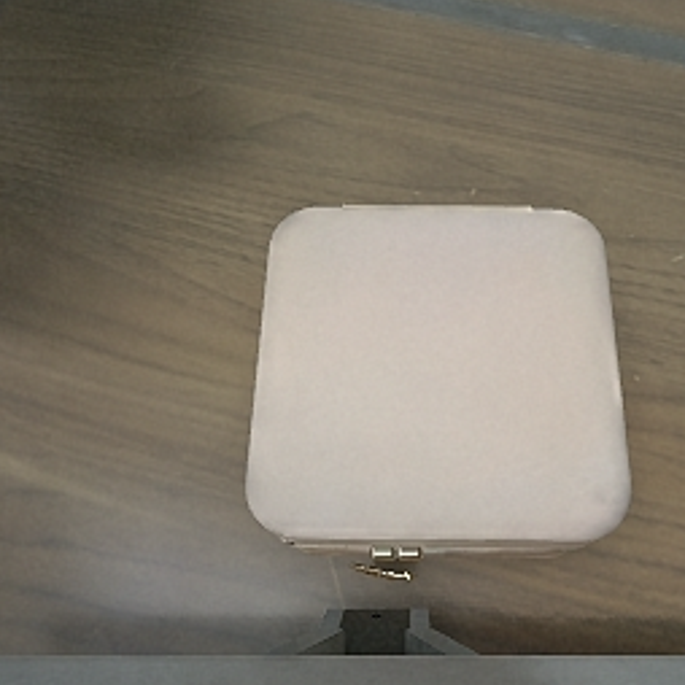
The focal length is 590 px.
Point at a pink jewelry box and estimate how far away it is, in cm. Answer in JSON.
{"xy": [413, 411], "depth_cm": 15.5}
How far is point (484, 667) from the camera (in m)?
0.114
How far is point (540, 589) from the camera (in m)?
0.186
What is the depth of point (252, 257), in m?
0.224
